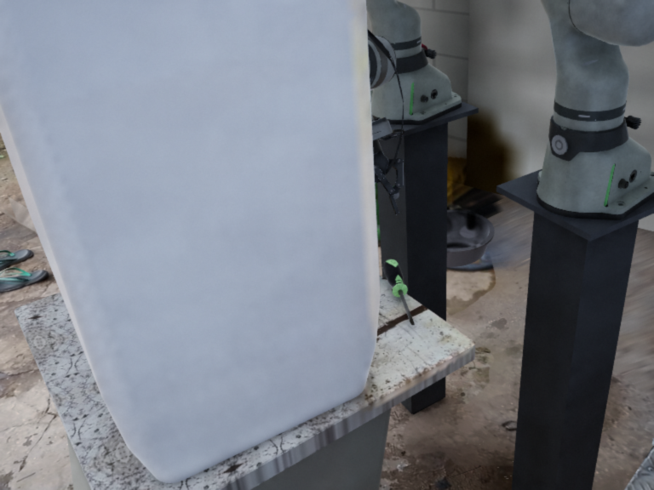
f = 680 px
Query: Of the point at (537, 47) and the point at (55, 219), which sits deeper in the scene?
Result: The point at (537, 47).
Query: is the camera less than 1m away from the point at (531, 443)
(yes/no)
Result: No.
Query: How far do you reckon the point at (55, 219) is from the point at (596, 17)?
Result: 0.774m.
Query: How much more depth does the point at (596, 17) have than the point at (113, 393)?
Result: 0.137m.
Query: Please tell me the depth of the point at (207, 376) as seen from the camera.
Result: 0.885m.
